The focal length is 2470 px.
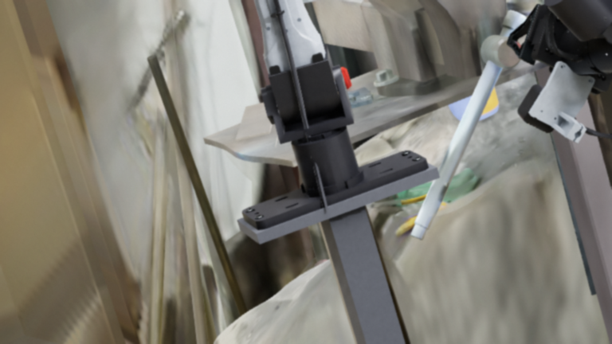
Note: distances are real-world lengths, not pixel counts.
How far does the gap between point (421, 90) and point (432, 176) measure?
0.40m

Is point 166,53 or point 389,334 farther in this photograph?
point 166,53

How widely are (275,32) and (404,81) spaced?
19.04 inches

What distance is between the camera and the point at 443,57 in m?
2.98

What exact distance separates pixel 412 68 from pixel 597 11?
0.44 meters

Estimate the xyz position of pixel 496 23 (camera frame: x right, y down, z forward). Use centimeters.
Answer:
(22.6, -17.6, 293.3)

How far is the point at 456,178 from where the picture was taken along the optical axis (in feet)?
11.53

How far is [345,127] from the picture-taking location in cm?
264.2

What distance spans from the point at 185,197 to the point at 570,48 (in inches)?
78.04

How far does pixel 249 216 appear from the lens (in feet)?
8.64

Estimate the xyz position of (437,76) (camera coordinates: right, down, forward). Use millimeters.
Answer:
(162, -118, 3034)

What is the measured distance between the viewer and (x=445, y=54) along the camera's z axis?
2977 mm

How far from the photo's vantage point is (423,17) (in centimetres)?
299.5

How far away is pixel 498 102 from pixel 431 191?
730 millimetres

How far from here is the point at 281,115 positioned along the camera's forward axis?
2.63 metres

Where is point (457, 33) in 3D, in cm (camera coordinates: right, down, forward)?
(17.9, -16.4, 292.0)

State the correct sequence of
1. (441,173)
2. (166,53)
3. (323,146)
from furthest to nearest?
(166,53), (441,173), (323,146)

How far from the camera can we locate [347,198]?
8.617ft

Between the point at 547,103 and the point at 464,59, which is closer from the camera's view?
the point at 547,103

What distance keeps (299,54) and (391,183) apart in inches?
6.70

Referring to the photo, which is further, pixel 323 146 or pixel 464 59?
pixel 464 59

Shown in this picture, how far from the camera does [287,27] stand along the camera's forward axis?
8.532 ft

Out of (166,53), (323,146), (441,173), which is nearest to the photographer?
(323,146)
